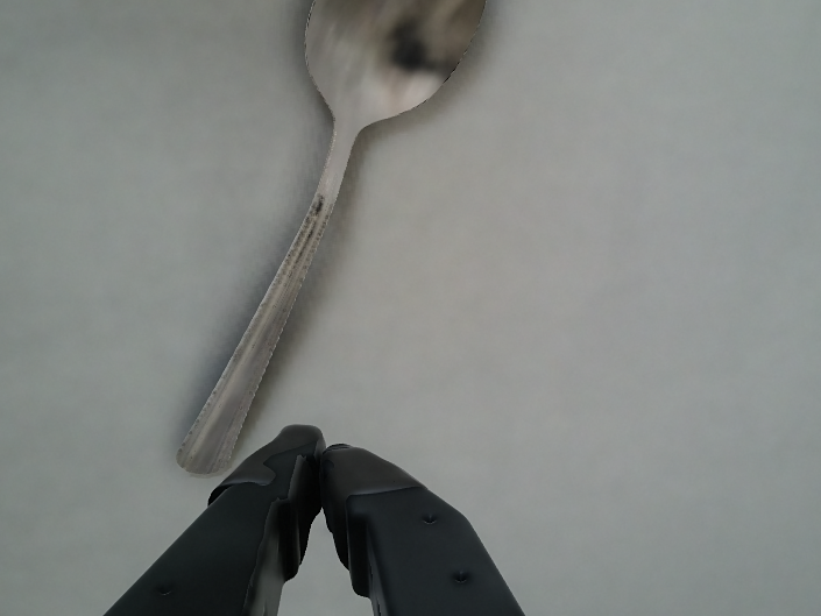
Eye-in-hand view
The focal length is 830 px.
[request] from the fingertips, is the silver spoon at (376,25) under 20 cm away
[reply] yes
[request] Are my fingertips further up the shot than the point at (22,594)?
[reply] yes
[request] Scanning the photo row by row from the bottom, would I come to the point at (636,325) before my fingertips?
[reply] no
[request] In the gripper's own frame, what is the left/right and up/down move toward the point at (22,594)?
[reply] left: 9.8 cm and down: 8.8 cm
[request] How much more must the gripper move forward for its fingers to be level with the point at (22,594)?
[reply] 5.9 cm
